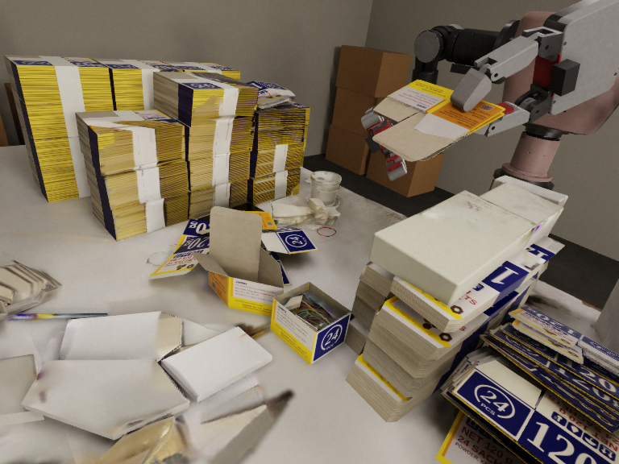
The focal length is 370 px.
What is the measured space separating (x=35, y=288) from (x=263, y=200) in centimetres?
58.3

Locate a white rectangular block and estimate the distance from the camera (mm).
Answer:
(472,231), 496 mm

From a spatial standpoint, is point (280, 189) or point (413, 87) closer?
point (413, 87)

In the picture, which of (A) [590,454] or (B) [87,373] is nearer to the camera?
(A) [590,454]

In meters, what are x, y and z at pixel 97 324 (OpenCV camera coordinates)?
(-0.327, 0.143, 0.579)

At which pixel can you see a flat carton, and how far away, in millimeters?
(429, 131), 535 millimeters

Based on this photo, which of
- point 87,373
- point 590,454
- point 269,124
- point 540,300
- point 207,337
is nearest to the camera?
point 590,454

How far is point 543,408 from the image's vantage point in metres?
0.46

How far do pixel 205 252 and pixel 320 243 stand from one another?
0.29 meters

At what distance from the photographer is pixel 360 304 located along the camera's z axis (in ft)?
2.01

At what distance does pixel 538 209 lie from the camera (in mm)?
695

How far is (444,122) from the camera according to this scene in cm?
54.1

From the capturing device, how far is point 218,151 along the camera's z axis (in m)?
0.89

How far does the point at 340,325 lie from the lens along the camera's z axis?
0.59 metres

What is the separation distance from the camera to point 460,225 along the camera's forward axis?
507 millimetres

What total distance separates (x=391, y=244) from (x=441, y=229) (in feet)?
0.29

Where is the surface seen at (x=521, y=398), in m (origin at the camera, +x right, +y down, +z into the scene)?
(0.265, 0.208, 0.467)

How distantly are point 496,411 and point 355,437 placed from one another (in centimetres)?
17.6

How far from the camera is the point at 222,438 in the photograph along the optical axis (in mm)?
464
